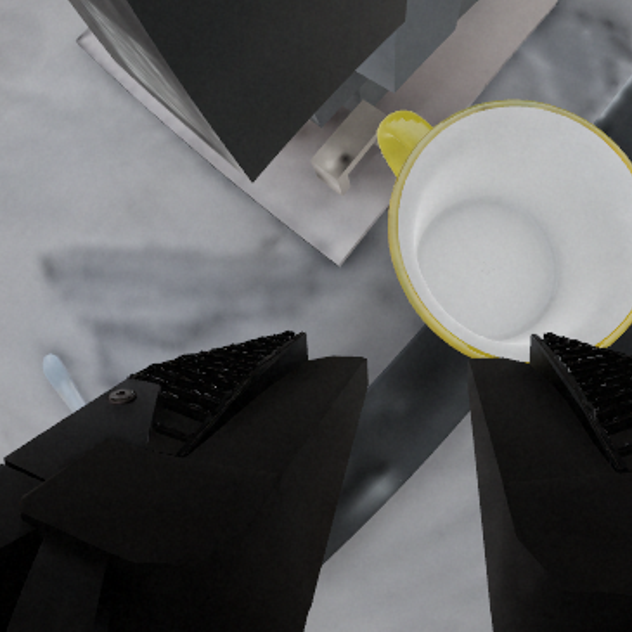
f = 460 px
Q: If I'm looking through this camera, how far away is the point at (168, 116)? (Unit: mm) Just the number.
A: 264
Q: Report the depth value at the point at (546, 208). (Unit: mm) Just the number.
A: 205
Q: Could you estimate how far the white mug seen at (485, 241) is from the camera? (Unit: mm) Just the number.
A: 227
Q: Camera-to-point at (231, 549) range? (Unit: mm) Just the number.
A: 42
